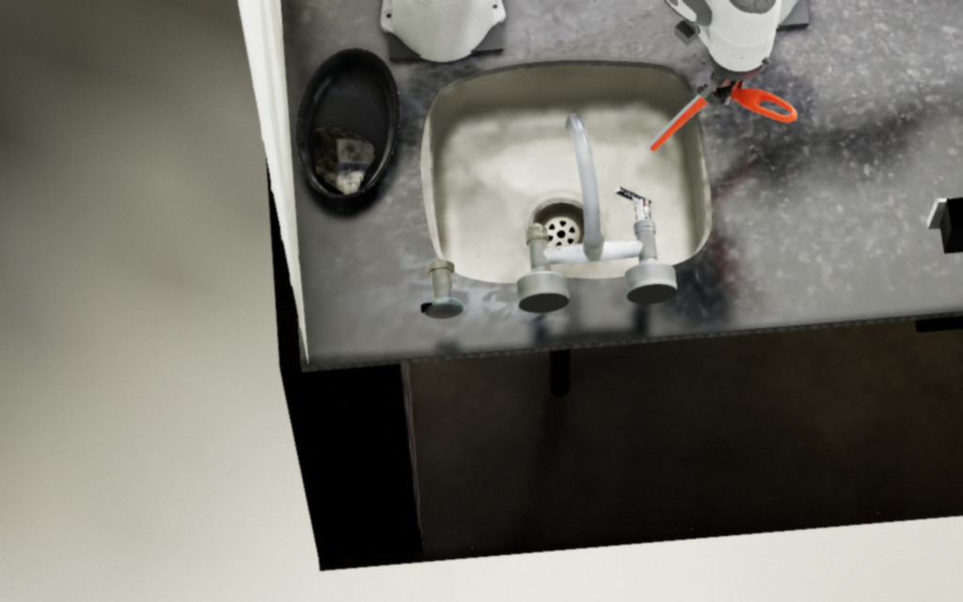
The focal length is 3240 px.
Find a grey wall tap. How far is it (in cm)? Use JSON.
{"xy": [641, 277], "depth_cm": 450.1}
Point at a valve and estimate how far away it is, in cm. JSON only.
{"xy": [447, 308], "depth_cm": 452.4}
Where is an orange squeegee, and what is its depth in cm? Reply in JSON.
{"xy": [747, 96], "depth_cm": 449.4}
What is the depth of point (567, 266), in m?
4.953
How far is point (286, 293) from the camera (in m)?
4.727
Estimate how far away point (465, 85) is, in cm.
491.3
